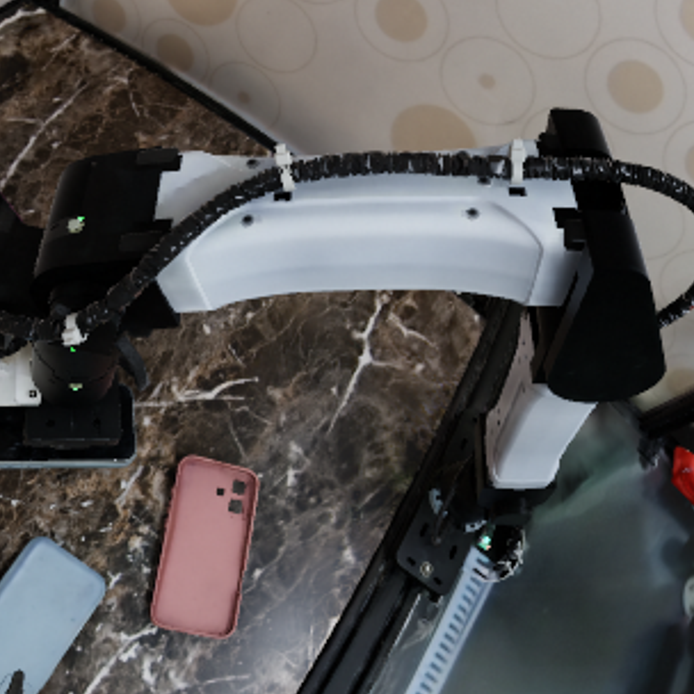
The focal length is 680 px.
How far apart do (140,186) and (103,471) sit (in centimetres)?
32.3

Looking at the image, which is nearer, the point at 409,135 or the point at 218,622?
the point at 218,622

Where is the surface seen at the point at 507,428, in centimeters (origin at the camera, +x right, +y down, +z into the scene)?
(11.3, 5.4, 46.4)

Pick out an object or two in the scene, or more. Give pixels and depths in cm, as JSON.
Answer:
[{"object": "light blue phone case", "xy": [28, 635], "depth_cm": 43.6}, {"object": "pink phone case", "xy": [186, 562], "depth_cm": 52.8}]

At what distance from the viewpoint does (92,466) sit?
0.523 meters

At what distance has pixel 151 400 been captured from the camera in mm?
579

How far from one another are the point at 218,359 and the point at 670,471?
0.652 meters

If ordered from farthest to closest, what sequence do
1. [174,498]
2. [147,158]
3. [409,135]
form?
[409,135]
[174,498]
[147,158]

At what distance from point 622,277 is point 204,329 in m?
0.453

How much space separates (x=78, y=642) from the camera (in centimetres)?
46.1

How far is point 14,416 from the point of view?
1.637 ft

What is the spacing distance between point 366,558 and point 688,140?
0.531 meters

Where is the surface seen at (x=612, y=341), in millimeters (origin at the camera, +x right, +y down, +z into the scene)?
(122, -5, 296)

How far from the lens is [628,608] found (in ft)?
2.435

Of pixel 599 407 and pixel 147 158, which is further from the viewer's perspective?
pixel 599 407

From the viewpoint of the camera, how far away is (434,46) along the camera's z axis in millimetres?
687

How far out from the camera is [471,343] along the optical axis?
79.3 centimetres

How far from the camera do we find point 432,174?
27.3 centimetres
